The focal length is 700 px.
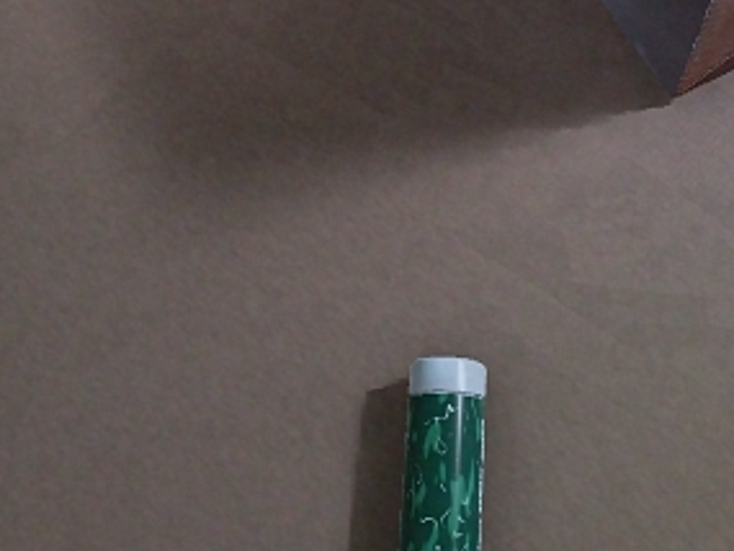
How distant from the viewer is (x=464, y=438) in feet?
0.421

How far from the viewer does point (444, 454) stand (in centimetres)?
12.7

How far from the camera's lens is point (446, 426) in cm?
12.9

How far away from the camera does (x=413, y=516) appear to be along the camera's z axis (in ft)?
0.414

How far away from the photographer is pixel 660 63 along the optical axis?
0.507 ft

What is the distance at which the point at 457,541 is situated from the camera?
12.3cm

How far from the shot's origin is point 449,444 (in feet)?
0.419

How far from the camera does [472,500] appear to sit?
0.126m
